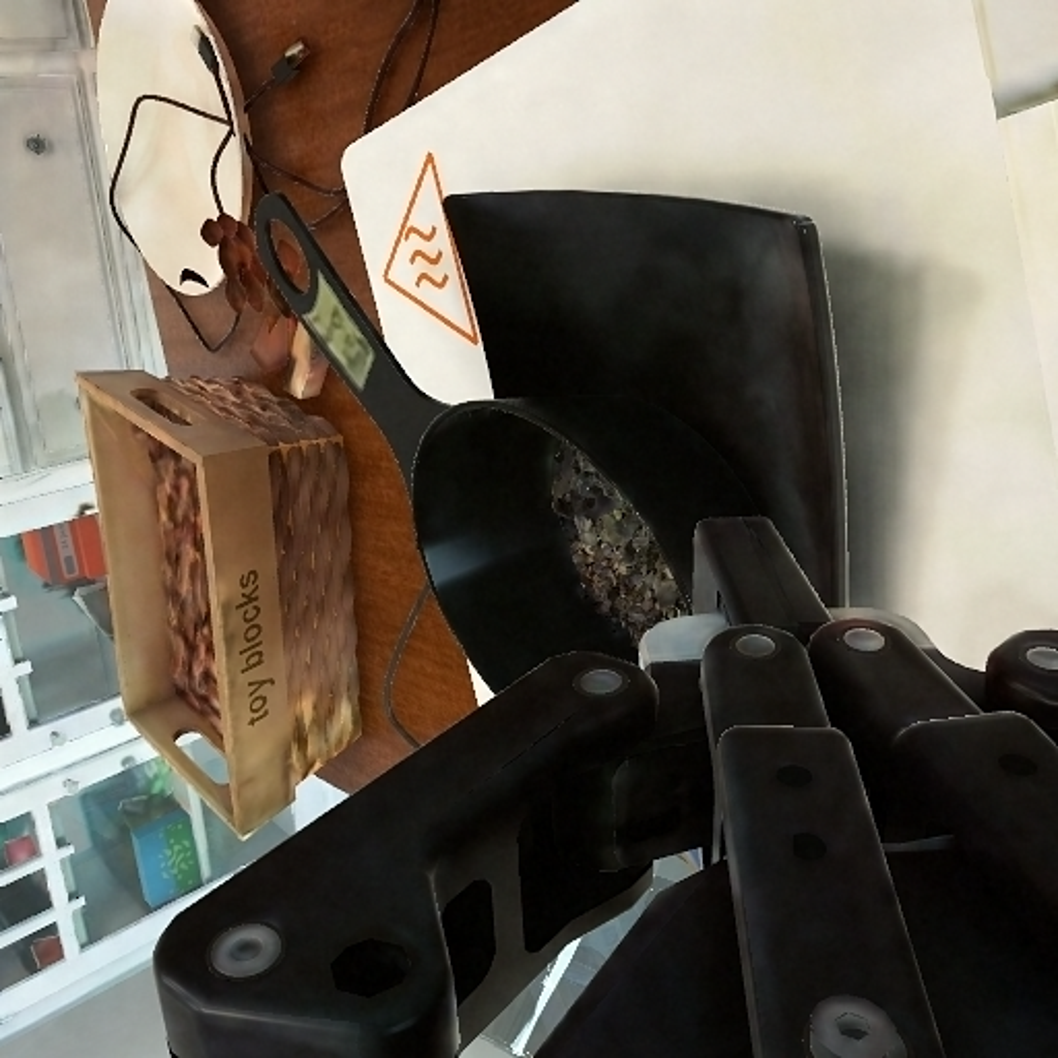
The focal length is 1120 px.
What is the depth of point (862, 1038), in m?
0.070
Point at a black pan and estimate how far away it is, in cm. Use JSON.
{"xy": [484, 598], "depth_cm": 27.8}
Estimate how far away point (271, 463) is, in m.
0.734
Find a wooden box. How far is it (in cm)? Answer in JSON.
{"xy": [271, 472], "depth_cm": 73.5}
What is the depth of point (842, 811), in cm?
9.1
